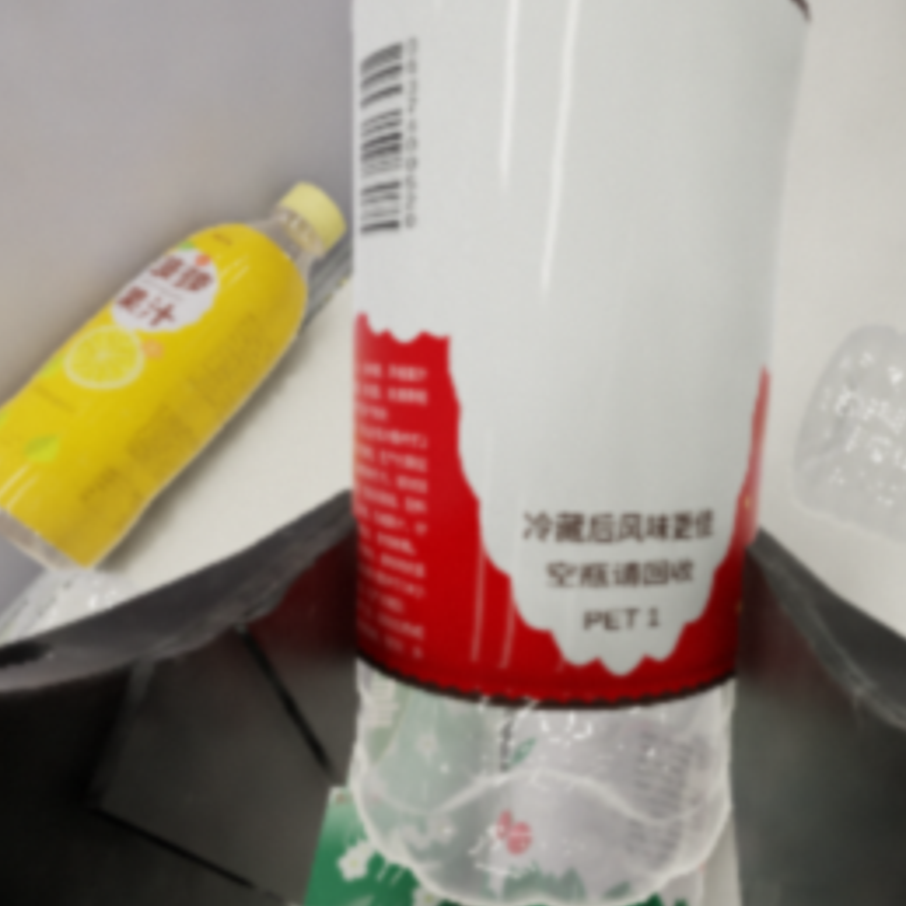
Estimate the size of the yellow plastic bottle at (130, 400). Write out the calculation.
Actual size ≈ 19.9 cm
Edge pixels: (0, 531), (314, 217)
Size in the image = sqrt((314 - 0)^2 + (531 - 217)^2) = 444 px
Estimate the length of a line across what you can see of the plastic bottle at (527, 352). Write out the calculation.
Actual size ≈ 5.7 cm
Edge pixels: (353, 352), (772, 353)
Size in the image = sqrt((772 - 353)^2 + (353 - 352)^2) = 419 px
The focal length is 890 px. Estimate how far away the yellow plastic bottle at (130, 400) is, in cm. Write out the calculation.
Distance = focal length * actual size / size in the image = 890 * 19.9 / 444 = 39.9 cm
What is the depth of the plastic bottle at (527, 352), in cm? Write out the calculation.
Distance = focal length * actual size / size in the image = 890 * 5.7 / 419 = 12.1 cm
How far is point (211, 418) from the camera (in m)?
0.403
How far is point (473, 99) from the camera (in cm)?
10.2
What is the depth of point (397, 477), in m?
0.118
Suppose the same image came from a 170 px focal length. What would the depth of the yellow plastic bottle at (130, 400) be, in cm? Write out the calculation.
Distance = focal length * actual size / size in the image = 170 * 19.9 / 444 = 7.6 cm
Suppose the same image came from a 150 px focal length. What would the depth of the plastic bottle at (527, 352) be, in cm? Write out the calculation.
Distance = focal length * actual size / size in the image = 150 * 5.7 / 419 = 2.0 cm
